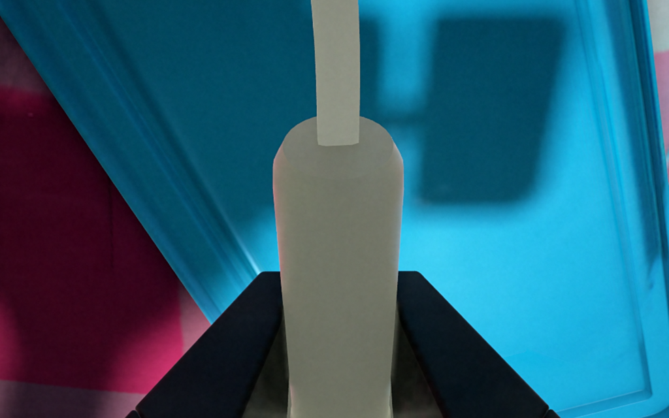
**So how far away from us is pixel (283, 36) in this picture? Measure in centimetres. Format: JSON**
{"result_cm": 20.4}

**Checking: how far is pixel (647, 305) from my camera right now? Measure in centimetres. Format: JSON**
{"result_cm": 26.8}

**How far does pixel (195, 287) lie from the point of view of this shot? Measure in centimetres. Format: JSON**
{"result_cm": 24.9}

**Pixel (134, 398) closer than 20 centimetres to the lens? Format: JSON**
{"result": false}

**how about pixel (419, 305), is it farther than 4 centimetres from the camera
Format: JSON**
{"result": true}

